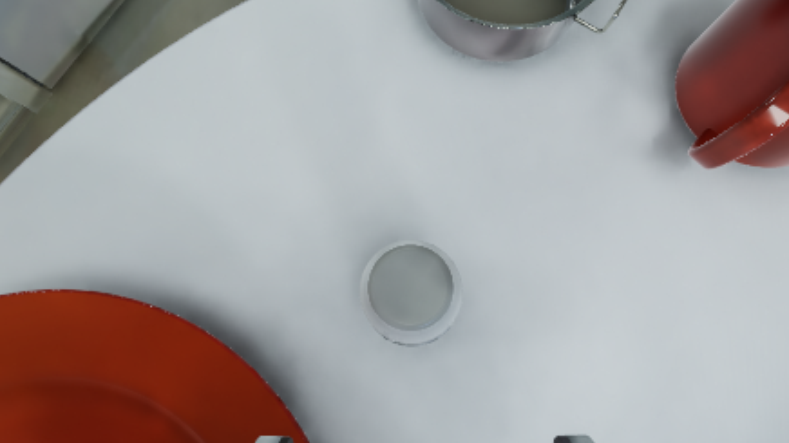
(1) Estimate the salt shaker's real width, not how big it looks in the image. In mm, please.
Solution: Around 35 mm
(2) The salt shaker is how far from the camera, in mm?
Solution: Around 131 mm
